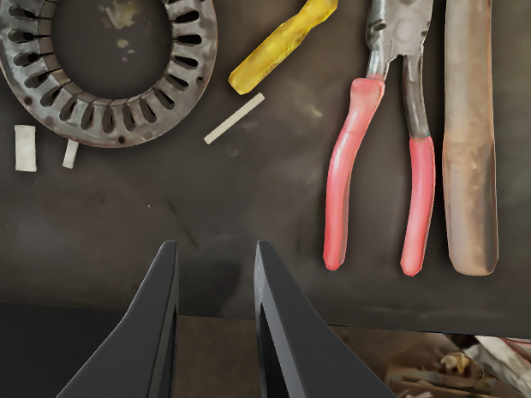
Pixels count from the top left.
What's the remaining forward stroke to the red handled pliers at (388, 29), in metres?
About 0.219 metres
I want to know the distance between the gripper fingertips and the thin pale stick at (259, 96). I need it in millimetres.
About 228 millimetres
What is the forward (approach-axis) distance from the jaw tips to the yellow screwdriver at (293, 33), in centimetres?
About 21.2 centimetres
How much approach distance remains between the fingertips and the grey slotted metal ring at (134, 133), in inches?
About 7.0 inches
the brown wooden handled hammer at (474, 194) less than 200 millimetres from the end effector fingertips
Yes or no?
No
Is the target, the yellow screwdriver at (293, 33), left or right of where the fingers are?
Right
